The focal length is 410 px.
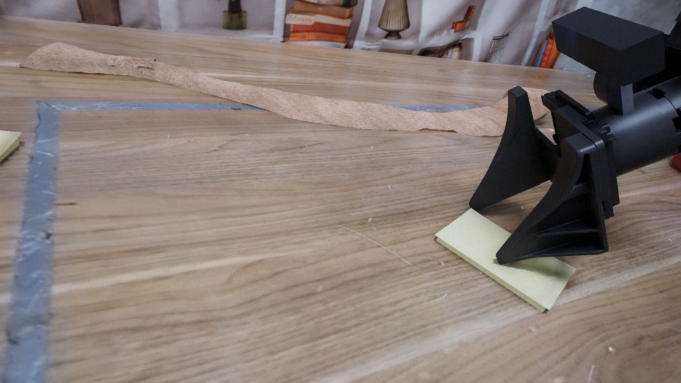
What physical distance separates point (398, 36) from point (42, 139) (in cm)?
68.4

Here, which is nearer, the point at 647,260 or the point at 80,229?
the point at 80,229

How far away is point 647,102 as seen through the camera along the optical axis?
311mm

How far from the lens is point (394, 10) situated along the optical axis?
32.62 inches

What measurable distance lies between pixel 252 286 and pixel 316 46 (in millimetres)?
613

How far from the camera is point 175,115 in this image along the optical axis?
17.55 inches

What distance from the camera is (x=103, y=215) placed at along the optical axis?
30.2cm

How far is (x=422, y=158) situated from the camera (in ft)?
1.645

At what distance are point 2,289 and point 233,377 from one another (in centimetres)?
14.2

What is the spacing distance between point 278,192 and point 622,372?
0.299m

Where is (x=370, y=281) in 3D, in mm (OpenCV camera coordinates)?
(22, 68, 310)

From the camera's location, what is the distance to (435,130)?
584 millimetres

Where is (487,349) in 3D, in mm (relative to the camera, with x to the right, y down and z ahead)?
(101, 109, 284)

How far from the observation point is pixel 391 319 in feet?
0.937

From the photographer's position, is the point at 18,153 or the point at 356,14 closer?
the point at 18,153

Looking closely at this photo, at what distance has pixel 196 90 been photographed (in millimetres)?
505

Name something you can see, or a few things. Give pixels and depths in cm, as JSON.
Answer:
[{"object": "tan wrap", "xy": [375, 116], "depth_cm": 57.3}]

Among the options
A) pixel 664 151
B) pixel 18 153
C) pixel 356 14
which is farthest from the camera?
pixel 356 14
